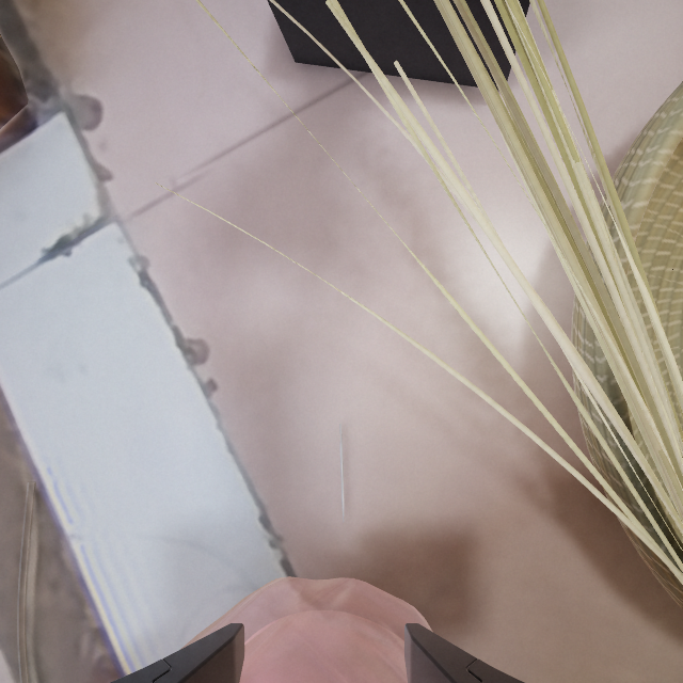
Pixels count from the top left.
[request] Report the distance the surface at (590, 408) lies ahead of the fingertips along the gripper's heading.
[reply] 10.1 cm
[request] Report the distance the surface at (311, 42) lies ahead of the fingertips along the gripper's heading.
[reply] 21.4 cm
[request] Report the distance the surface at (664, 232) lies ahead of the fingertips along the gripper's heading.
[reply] 15.5 cm
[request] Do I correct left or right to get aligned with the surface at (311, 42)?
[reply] left
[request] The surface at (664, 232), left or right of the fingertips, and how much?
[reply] 17.9 cm right
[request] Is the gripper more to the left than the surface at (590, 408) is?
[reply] yes
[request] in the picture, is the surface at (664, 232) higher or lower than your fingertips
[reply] higher
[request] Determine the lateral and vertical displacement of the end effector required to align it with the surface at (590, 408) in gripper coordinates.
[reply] 11.9 cm right and 4.4 cm up
